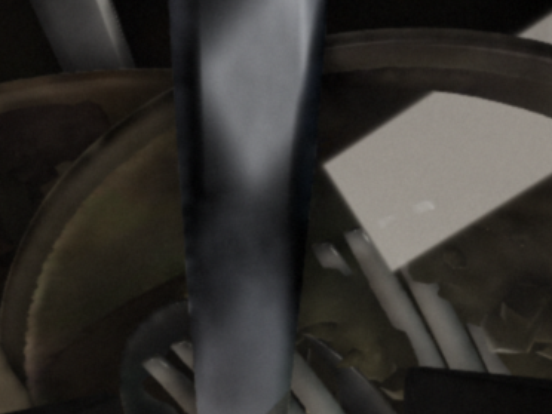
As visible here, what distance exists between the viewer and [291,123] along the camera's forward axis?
67 mm

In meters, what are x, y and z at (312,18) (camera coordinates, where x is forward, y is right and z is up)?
(0.064, 0.003, 0.018)

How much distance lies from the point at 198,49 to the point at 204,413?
0.043 metres

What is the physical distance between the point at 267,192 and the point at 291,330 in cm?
1.8

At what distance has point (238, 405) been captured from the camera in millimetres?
78

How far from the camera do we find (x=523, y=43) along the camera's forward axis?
0.065m

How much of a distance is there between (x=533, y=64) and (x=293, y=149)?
0.98 inches

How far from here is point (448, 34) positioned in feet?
0.213

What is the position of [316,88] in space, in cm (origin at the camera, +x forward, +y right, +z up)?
(6.6, 0.4, 1.2)

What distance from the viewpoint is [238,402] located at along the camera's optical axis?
0.256 feet

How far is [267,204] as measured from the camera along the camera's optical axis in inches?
2.73

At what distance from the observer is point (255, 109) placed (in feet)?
0.215

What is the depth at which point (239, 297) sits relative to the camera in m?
0.073
